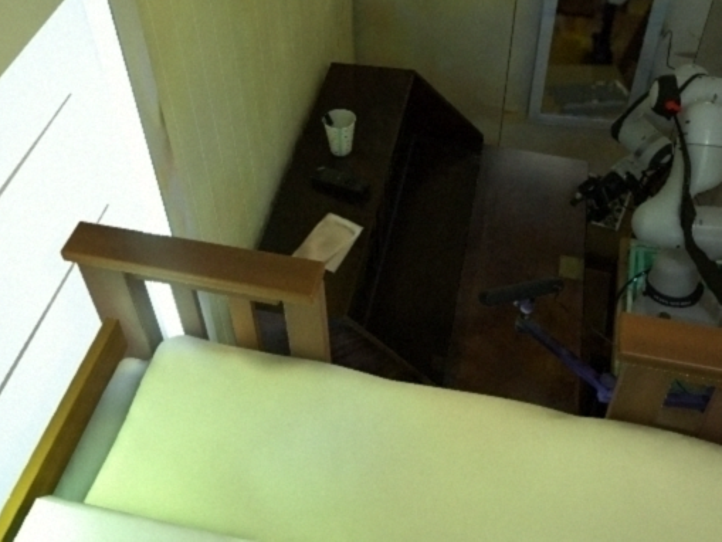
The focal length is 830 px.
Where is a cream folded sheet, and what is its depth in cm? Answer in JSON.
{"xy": [325, 244], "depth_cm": 211.4}
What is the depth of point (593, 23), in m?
2.77
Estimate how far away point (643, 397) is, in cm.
101.7
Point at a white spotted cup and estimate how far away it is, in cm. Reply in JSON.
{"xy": [343, 135], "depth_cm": 230.3}
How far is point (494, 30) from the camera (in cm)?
292.1
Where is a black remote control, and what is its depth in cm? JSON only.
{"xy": [329, 182], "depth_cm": 225.3}
